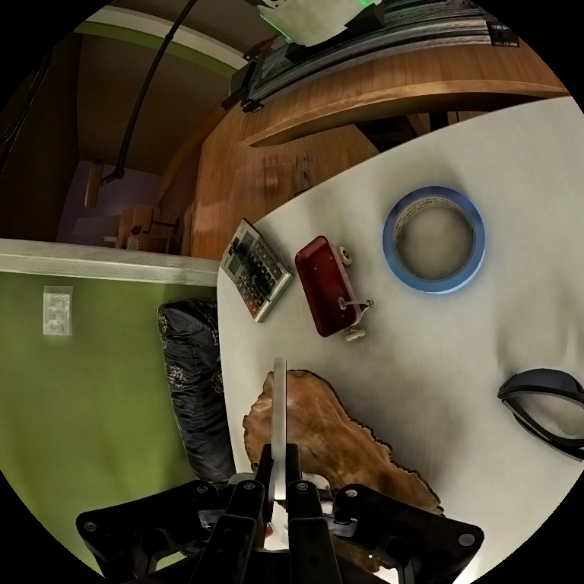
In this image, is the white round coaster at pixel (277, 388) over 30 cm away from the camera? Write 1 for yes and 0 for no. 0
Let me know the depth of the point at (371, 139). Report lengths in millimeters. Roughly 370 mm.
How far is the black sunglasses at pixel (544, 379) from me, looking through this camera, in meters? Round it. The depth is 0.09 m.
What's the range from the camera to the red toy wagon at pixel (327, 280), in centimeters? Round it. Around 25 cm.
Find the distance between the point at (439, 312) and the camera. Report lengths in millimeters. Maybe 187 mm.
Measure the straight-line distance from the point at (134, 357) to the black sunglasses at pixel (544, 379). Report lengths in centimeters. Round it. About 107 cm apart.
